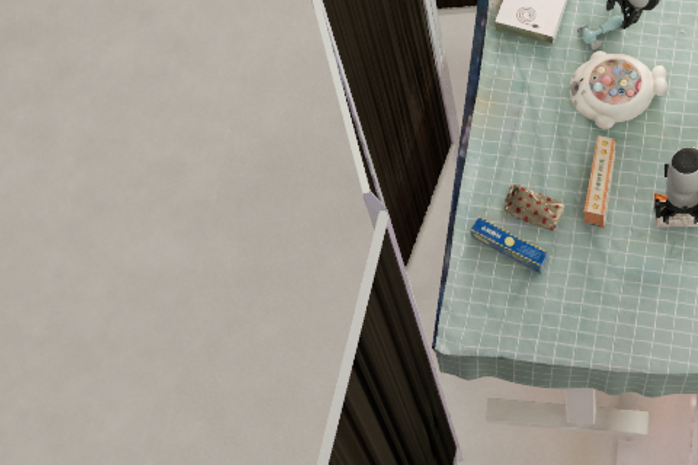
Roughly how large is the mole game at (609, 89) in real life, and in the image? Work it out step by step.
Physical size ≈ 21.7 cm
Endpoints: (580, 113), (642, 63)
Size in pixels = √((642 − 580)² + (113 − 63)²) = 80 px
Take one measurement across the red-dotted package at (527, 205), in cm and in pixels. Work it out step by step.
Physical size ≈ 15.5 cm
Endpoints: (506, 197), (561, 219)
Size in pixels = √((561 − 506)² + (219 − 197)²) = 59 px
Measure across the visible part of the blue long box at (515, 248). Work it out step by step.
Physical size ≈ 21.3 cm
Endpoints: (472, 226), (546, 264)
Size in pixels = √((546 − 472)² + (264 − 226)²) = 83 px
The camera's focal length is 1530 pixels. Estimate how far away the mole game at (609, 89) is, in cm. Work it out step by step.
Depth = focal length × physical size ÷ size in pixels = 1530 × 21.7 ÷ 80 = 415.0 cm
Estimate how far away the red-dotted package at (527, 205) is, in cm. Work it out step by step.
Depth = focal length × physical size ÷ size in pixels = 1530 × 15.5 ÷ 59 = 401.9 cm
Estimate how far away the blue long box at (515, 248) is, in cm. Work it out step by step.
Depth = focal length × physical size ÷ size in pixels = 1530 × 21.3 ÷ 83 = 392.6 cm
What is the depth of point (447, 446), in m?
4.153
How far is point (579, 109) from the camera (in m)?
4.086
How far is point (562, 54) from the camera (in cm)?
418.1
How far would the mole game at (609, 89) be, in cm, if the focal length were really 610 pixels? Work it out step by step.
Depth = focal length × physical size ÷ size in pixels = 610 × 21.7 ÷ 80 = 165.5 cm
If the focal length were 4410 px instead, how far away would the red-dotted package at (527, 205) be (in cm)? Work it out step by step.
Depth = focal length × physical size ÷ size in pixels = 4410 × 15.5 ÷ 59 = 1158.6 cm
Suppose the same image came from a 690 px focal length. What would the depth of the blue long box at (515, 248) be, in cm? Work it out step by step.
Depth = focal length × physical size ÷ size in pixels = 690 × 21.3 ÷ 83 = 177.1 cm
